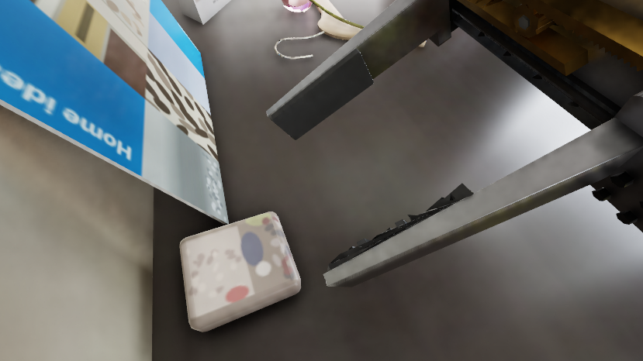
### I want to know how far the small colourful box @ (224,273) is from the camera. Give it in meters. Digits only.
0.141

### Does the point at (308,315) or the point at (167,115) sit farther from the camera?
point at (167,115)

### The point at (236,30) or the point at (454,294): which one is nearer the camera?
point at (454,294)

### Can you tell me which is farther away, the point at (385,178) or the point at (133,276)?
point at (385,178)

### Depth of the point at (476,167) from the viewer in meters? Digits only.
0.230

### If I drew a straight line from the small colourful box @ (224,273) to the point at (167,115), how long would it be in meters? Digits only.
0.111

